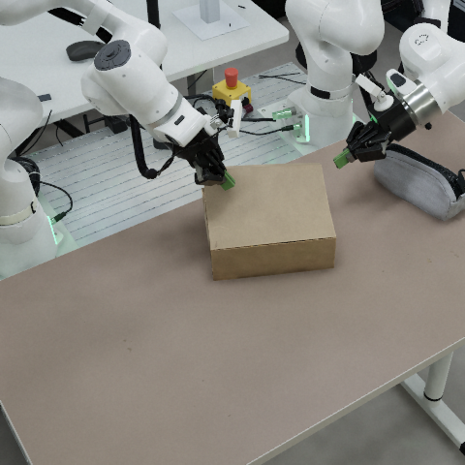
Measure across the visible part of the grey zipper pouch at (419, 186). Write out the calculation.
Real span ≈ 10.5 cm
Opposite edges: (413, 205), (430, 159)
Span in the image = √((430 - 413)² + (205 - 159)²) = 49 px
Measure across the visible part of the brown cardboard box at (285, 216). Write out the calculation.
Real span ≈ 24.4 cm
Opposite edges: (205, 225), (330, 211)
Span in the image = √((330 - 205)² + (225 - 211)²) = 126 px
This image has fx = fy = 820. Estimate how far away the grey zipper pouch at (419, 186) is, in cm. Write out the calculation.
Depth = focal length × real span / span in the image = 820 × 10.5 / 49 = 175.7 cm
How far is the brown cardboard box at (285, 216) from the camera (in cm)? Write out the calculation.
Depth = focal length × real span / span in the image = 820 × 24.4 / 126 = 158.8 cm
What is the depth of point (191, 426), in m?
1.365
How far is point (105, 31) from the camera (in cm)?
148.7
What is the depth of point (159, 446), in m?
1.337
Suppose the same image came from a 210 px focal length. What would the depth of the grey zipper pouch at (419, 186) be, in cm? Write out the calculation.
Depth = focal length × real span / span in the image = 210 × 10.5 / 49 = 45.0 cm
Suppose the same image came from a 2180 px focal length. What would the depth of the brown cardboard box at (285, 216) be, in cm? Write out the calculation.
Depth = focal length × real span / span in the image = 2180 × 24.4 / 126 = 422.2 cm
